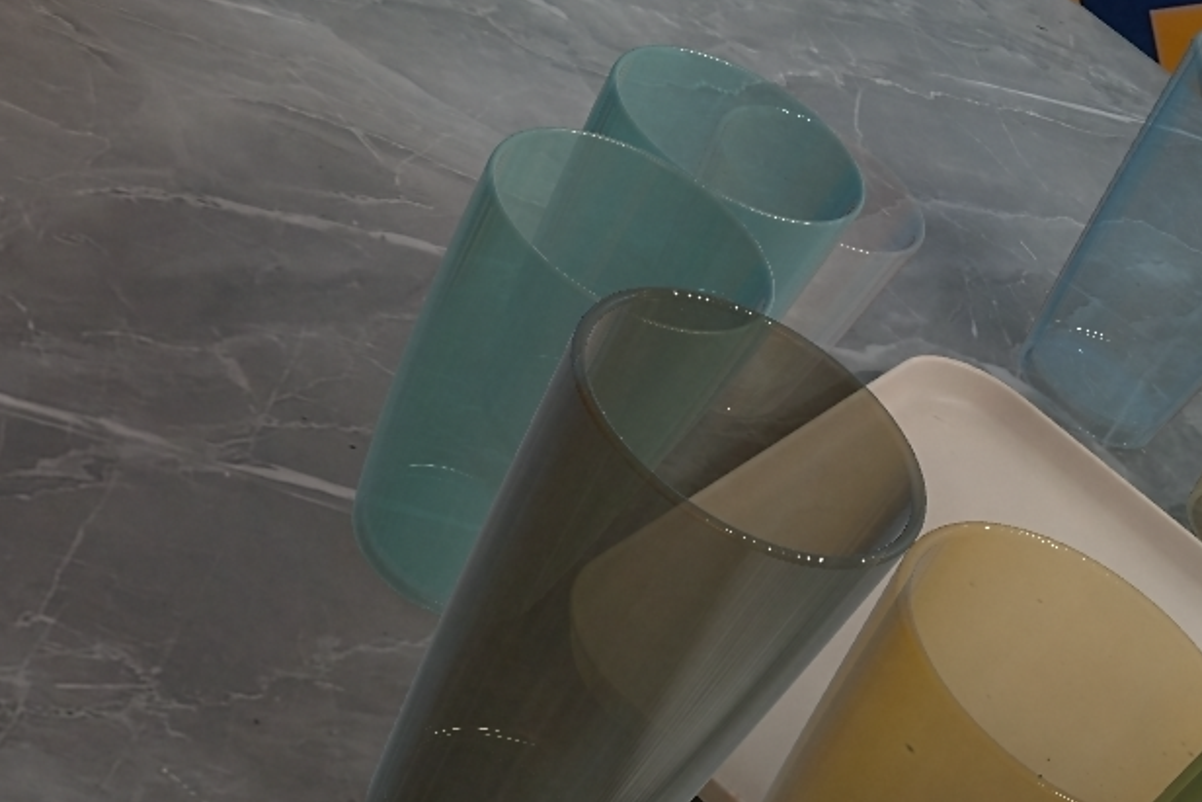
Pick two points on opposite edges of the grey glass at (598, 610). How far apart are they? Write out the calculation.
Physical span ~ 7.3 cm
Opposite edges: (487, 515), (747, 736)
Span in the image = sqrt((747 - 487)**2 + (736 - 515)**2) = 341 px
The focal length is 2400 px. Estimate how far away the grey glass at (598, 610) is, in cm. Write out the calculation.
Distance = focal length * physical span / span in the image = 2400 * 7.3 / 341 = 51.4 cm
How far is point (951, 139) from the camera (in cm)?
102.2
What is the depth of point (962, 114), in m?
1.05
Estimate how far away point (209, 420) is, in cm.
64.3
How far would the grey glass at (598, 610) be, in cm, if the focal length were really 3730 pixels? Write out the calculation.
Distance = focal length * physical span / span in the image = 3730 * 7.3 / 341 = 79.9 cm
